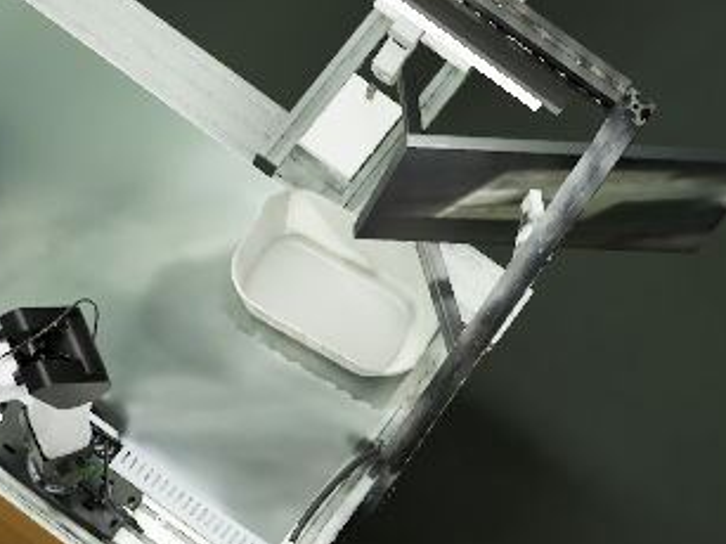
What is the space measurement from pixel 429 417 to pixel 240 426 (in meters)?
0.28

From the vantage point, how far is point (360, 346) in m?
4.55

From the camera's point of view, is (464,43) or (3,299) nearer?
(464,43)

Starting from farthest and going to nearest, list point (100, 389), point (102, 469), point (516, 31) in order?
point (102, 469) > point (100, 389) > point (516, 31)

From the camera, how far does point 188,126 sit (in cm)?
461.6

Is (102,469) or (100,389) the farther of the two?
(102,469)

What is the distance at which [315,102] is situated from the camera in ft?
15.25

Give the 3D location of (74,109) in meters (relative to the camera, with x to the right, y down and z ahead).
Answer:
(-0.343, -0.193, 4.587)

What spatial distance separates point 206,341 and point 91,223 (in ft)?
0.64

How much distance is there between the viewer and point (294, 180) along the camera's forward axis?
4625 millimetres

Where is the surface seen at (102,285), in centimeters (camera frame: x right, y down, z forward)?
(-30.3, 1.5, 450.3)

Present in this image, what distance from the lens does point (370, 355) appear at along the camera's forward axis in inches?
179.05

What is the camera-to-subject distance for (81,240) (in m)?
4.52

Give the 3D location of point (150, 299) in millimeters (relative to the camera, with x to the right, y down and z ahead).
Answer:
(-249, 32, 4510)

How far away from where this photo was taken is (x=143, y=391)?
446.0cm

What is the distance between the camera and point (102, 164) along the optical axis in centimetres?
456.7

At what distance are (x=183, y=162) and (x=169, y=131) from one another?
1.68 inches

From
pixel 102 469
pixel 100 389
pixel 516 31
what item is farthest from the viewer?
pixel 102 469

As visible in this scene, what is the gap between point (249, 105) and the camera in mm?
4650

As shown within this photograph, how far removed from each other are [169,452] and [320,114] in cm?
47.7

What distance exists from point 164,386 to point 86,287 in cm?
15.0

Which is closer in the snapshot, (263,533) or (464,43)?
(464,43)

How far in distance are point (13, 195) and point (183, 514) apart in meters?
0.43
